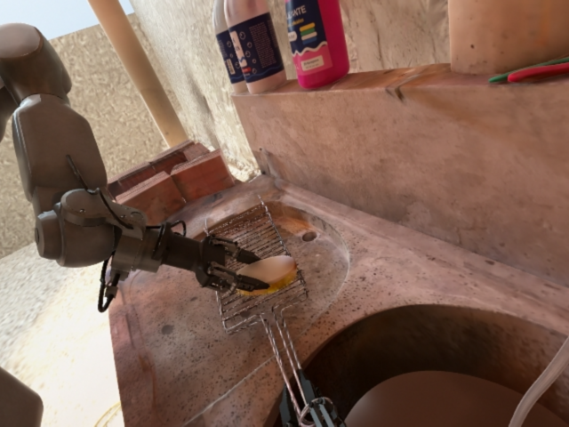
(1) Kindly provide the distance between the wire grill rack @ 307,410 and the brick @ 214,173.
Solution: About 824 millimeters, straight-line.
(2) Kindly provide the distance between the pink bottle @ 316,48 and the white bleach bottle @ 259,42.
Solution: About 201 millimeters, straight-line.
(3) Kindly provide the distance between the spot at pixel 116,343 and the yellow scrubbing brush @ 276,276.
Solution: About 356 millimeters, straight-line.
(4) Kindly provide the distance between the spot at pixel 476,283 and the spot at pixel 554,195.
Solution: About 165 millimeters, straight-line.
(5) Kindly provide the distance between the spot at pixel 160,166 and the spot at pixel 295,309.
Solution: About 917 millimeters, straight-line.
